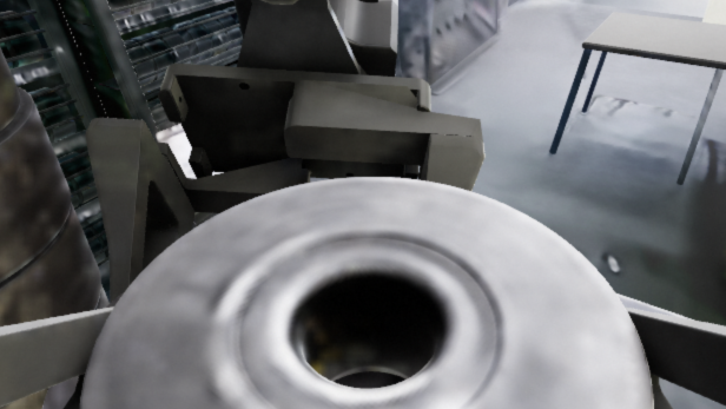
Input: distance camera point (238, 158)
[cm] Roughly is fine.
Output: 24 centimetres
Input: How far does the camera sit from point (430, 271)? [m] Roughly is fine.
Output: 0.11 metres
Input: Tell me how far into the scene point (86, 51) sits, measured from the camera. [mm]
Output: 1215 millimetres
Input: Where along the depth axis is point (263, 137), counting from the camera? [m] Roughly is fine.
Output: 0.22 metres
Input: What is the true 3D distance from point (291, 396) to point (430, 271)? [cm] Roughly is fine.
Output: 4 centimetres
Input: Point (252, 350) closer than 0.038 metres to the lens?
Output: no
